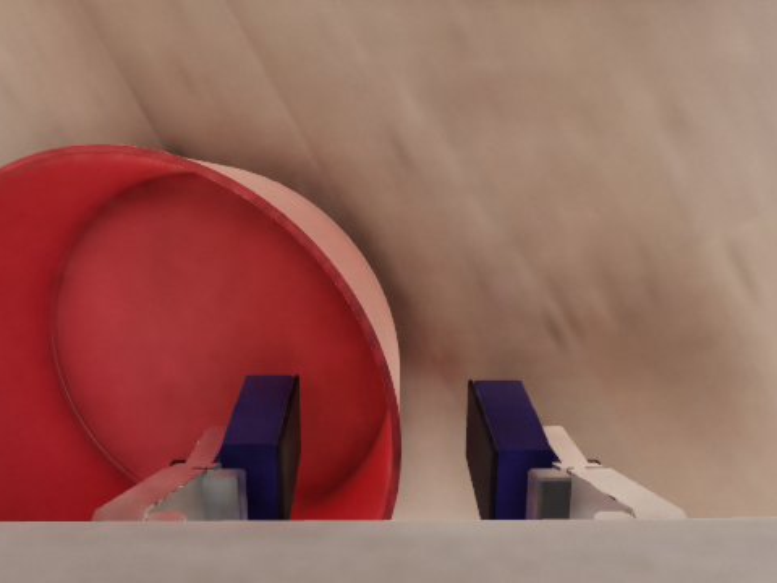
Work out where to send the fingers, relative to themselves, to reach point <110, 219>. I need it in inches.
left by 2.7 inches, up by 1.4 inches, forward by 1.7 inches

The gripper should point straight at point <120, 429>. How far must it move in each in-plane direction? I need it in inches.
left by 2.8 inches, down by 1.0 inches

Find: distance between gripper tips and point <141, 355>. I need it in inches.
3.0 inches

How far must I push the gripper forward so the fingertips line up with point <120, 429>? I need it in inches.
1.8 inches

